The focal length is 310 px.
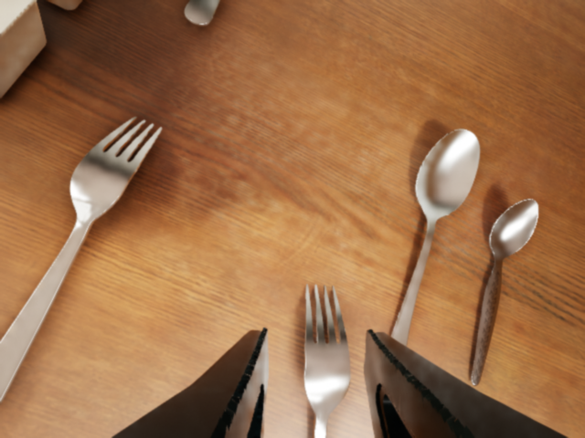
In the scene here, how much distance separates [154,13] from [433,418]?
0.26 metres

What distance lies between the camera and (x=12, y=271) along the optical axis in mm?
157

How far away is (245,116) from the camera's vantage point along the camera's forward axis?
0.21m

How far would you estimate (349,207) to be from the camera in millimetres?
209

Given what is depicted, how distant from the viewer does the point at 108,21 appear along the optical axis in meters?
0.20

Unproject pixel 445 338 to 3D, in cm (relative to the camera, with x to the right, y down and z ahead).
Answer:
(10.1, 7.8, 20.2)

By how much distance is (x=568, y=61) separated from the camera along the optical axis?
300 mm

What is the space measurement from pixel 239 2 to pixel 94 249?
20.0cm

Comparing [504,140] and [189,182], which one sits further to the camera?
[504,140]

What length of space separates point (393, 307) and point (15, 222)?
222 millimetres

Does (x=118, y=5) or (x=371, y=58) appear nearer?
(x=118, y=5)

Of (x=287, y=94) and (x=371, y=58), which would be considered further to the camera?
(x=371, y=58)

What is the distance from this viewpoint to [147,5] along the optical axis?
210 millimetres

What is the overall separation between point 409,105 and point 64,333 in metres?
0.27

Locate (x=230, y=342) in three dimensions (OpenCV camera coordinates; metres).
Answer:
(-0.035, 0.069, 0.172)

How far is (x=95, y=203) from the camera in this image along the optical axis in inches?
6.28

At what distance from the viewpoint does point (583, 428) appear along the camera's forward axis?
210mm
